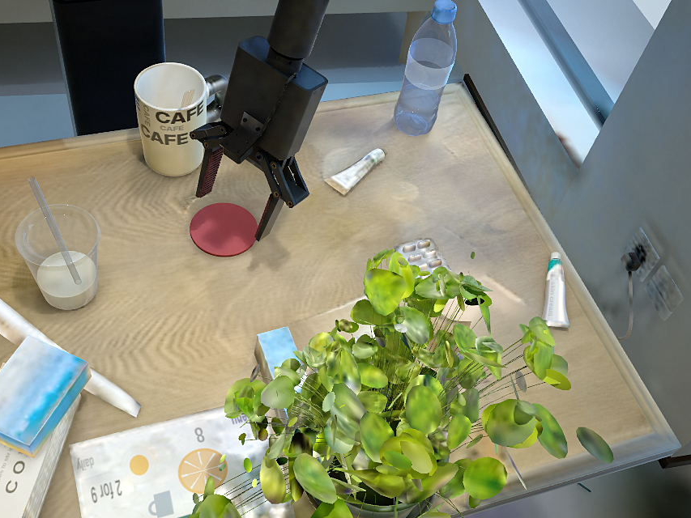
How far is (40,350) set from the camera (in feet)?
2.717

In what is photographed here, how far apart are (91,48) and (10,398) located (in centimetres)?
63.5

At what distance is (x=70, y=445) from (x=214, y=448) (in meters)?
0.152

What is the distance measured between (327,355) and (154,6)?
2.407 ft

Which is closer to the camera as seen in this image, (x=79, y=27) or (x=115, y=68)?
(x=79, y=27)

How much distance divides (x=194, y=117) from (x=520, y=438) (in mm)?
596

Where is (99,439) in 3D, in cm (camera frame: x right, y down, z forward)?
(-26.5, 19.5, 86.1)

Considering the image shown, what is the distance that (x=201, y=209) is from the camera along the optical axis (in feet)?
3.491

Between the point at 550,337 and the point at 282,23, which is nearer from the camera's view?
the point at 550,337

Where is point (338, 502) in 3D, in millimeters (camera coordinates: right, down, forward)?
(-6, 195, 640)

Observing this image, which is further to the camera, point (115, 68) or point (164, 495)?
point (115, 68)

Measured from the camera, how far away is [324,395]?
2.514ft

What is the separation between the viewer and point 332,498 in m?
0.630

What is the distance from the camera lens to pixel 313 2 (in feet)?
2.499

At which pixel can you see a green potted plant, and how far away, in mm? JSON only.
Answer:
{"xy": [383, 461], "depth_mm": 605}

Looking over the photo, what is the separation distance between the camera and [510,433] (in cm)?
65.0

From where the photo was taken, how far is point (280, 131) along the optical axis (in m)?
0.846

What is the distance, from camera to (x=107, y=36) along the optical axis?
121.8 centimetres

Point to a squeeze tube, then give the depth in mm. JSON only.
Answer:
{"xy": [347, 180], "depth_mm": 1127}

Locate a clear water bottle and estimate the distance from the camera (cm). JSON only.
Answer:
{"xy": [437, 49], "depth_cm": 107.8}

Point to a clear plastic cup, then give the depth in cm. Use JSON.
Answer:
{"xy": [59, 266], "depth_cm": 85.9}
